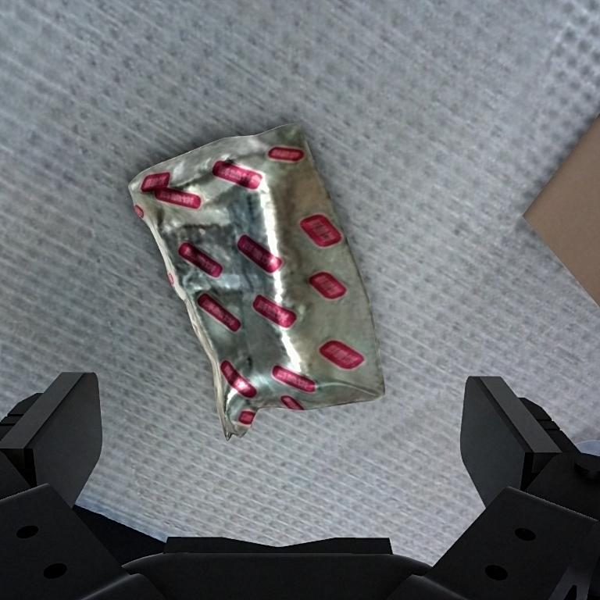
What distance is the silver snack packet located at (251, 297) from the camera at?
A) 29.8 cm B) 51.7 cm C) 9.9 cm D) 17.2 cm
A
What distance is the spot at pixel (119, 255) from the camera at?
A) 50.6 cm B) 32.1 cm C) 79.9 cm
B
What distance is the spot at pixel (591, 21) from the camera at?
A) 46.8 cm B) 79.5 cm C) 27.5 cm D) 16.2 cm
C
